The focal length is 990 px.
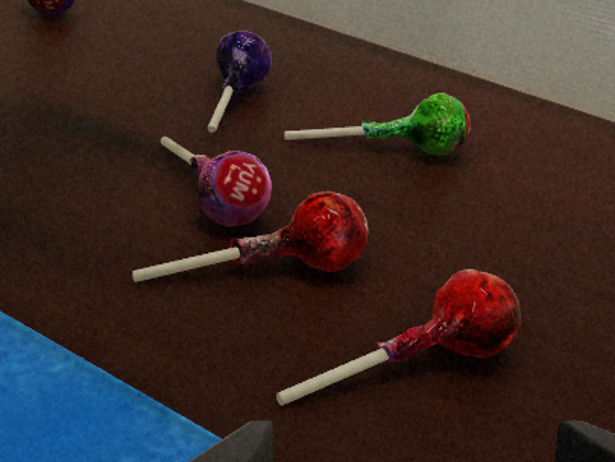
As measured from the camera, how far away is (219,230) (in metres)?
0.35

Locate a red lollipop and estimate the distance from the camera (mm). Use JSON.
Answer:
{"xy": [471, 304], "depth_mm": 282}

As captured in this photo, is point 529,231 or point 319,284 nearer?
point 319,284

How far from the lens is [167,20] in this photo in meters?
0.55

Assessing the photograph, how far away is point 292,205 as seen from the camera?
1.219 ft

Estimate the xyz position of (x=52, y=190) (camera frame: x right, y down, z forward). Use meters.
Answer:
(-0.091, -0.014, 0.357)

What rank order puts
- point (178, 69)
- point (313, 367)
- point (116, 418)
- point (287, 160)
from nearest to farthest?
point (116, 418) < point (313, 367) < point (287, 160) < point (178, 69)

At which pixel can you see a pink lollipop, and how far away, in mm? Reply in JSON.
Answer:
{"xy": [220, 186], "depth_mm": 335}

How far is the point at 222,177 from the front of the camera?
1.101 feet

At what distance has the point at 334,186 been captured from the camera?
392 mm

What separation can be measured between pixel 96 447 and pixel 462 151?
0.881 ft

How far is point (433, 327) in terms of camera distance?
284 mm

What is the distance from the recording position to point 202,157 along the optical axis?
1.207ft

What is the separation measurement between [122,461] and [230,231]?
14.5 centimetres

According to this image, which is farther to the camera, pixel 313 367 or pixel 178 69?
pixel 178 69

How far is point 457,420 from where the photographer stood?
269mm

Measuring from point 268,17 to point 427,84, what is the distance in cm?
11.9

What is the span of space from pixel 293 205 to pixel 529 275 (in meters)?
0.09

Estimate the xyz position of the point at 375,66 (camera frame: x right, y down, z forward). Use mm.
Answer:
(37, -88, 532)
